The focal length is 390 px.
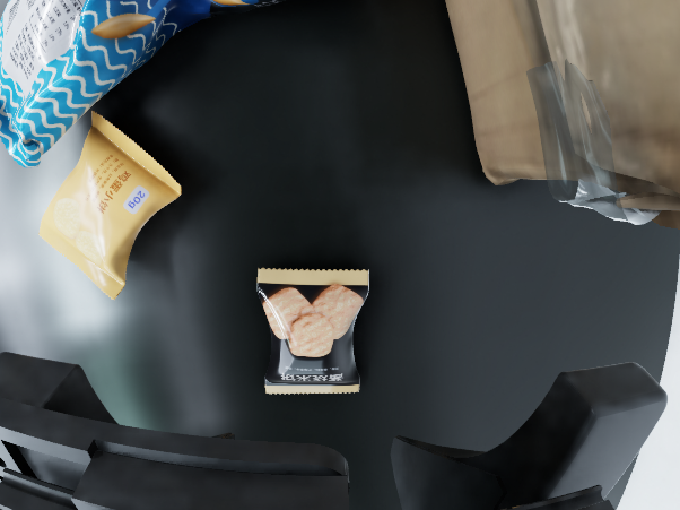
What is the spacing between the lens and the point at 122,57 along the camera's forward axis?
0.137 metres

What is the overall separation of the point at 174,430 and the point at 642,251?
336 millimetres

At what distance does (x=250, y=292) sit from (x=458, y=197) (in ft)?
0.396

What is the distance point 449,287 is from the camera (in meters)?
0.210

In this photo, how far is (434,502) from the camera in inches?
3.80

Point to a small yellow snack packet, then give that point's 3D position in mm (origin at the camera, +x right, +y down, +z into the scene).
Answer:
(113, 206), at (-104, -23, 159)

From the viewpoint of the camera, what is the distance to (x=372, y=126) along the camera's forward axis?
18.8cm

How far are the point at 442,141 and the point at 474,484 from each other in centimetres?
16.2

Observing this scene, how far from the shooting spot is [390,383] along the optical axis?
220 millimetres

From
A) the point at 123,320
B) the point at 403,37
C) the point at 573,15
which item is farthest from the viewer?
the point at 123,320

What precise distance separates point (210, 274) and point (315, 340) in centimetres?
6.6

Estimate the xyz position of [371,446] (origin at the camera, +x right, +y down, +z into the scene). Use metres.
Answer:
(0.021, 0.122, 0.230)

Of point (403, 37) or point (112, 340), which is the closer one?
point (403, 37)

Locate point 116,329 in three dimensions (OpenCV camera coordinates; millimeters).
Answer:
(-131, 45, 202)

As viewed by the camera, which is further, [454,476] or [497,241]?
[497,241]

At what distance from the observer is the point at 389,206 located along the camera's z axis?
19.8 cm

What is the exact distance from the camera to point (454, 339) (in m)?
0.217

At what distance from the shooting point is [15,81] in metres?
0.132
